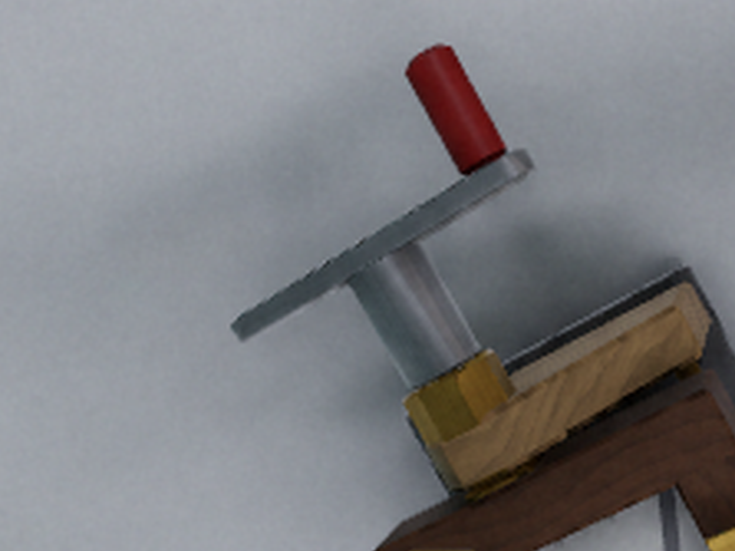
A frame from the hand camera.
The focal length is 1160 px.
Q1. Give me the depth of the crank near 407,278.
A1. 10.4 inches.

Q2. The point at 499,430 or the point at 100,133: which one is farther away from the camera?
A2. The point at 100,133.

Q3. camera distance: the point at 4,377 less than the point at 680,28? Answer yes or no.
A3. No.

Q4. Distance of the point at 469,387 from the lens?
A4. 10.2 inches.

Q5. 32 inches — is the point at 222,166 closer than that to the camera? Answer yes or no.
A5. Yes.

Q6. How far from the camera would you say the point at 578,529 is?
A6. 10.0 inches.

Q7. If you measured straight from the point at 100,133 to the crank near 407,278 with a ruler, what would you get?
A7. 5.7 inches.

